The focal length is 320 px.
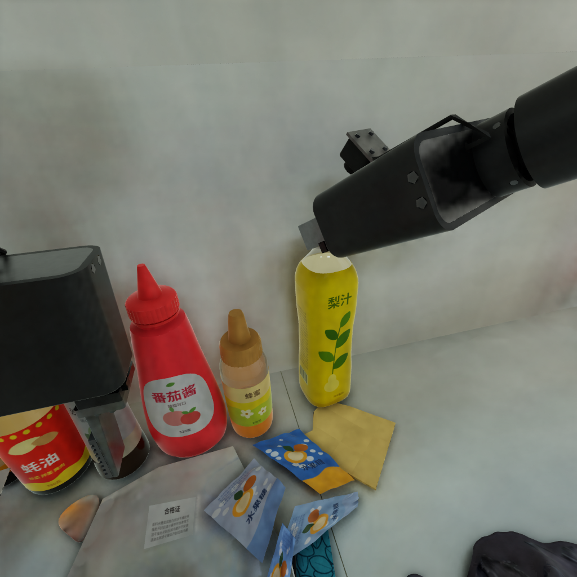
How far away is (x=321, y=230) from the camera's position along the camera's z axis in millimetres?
199

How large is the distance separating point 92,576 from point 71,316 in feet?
0.746

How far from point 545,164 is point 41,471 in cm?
42.7

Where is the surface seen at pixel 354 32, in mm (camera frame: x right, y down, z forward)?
(54, -210, 265)

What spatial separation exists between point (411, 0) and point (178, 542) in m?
0.479

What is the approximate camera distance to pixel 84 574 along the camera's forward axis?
0.245 m

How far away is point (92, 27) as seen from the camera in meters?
0.226

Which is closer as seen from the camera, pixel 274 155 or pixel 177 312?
pixel 177 312

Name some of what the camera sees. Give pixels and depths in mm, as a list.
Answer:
- blue snack packet [255, 486]: 275 mm
- red ketchup squeeze bottle [186, 409]: 299 mm
- tan yellow sheet [353, 426]: 352 mm
- yellow drink bottle [334, 295]: 299 mm
- amber honey squeeze bottle [242, 403]: 316 mm

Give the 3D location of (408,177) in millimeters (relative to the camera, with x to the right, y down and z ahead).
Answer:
(53, -49, 144)

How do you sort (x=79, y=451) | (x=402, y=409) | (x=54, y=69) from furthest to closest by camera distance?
(x=402, y=409) → (x=79, y=451) → (x=54, y=69)

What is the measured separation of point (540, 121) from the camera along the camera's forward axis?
5.60 inches

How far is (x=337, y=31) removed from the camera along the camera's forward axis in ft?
0.859

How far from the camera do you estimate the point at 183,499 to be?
11.33 inches

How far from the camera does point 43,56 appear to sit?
227 mm

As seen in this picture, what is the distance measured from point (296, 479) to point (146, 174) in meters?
0.312

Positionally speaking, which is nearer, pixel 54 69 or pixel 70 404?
pixel 54 69

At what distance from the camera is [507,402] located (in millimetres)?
374
